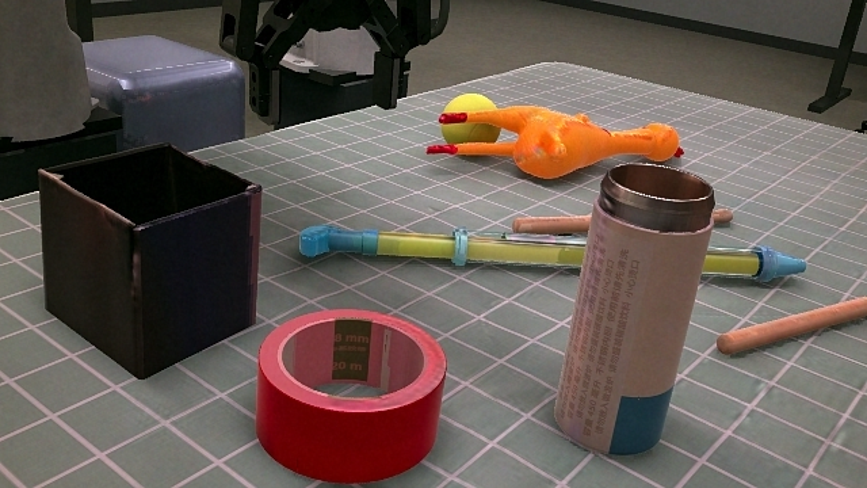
[INFO] real width of the black box: 140 millimetres.
[INFO] the black box or the orange rubber chicken @ (534, 151) in front: The black box.
[INFO] the red tape roll - width: 98 millimetres.
